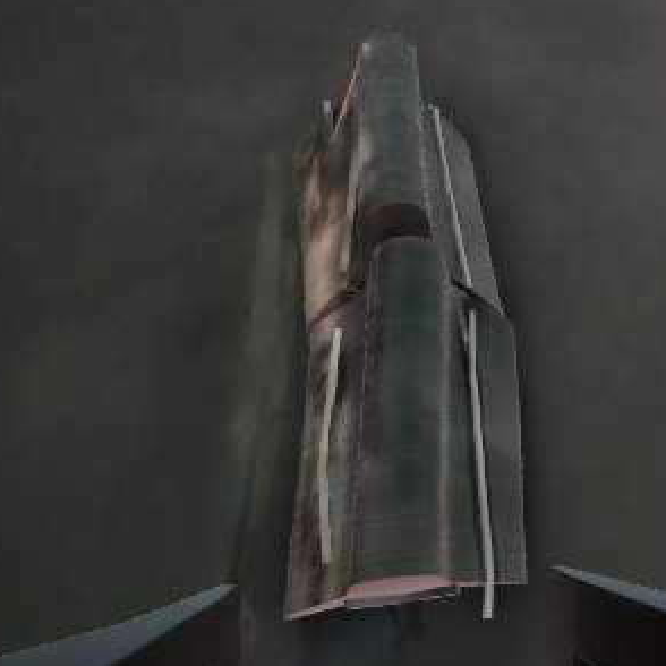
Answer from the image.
Say the depth of the spot at pixel (50, 44). In cm, please. No need to be exact. Estimated at 34 centimeters.
How much is the distance from the spot at pixel (465, 449) to the spot at pixel (547, 60)? In cm, please. No need to be exact. Approximately 21 centimeters.
Depth order question: does the spot at pixel (465, 449) come after the spot at pixel (544, 48) going away from the camera? No.
Compute the depth of the spot at pixel (547, 60) in camera coordinates. In cm, please. No need to be exact. Around 32 centimeters.
depth from camera for the spot at pixel (508, 141)
In cm, please. No need to be exact. Roughly 30 centimeters from the viewpoint.
Measure the straight-line distance from the spot at pixel (50, 44) to the spot at pixel (544, 48). In cm, please. No need to be exact. That's roughly 25 centimeters.
Tell me how far it is between the spot at pixel (340, 3) and the spot at pixel (662, 139). In cm, please. No need to be exact. It's about 18 centimeters.
